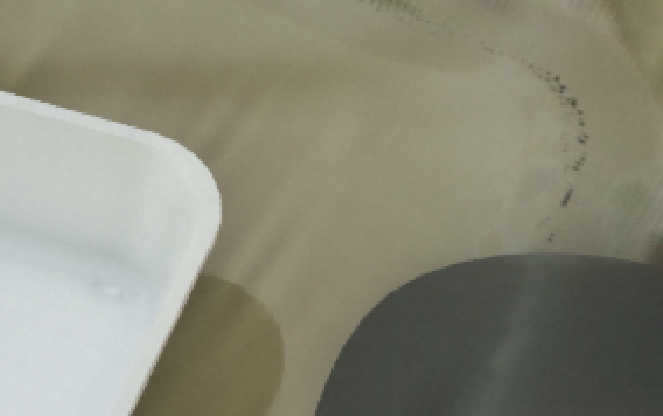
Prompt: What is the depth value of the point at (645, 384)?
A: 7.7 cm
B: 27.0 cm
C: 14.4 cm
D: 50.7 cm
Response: D: 50.7 cm

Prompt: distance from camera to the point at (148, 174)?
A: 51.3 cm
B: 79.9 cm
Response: A: 51.3 cm

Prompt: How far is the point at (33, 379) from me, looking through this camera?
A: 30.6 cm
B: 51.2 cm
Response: B: 51.2 cm

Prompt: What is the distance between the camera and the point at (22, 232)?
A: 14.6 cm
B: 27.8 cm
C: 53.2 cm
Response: C: 53.2 cm

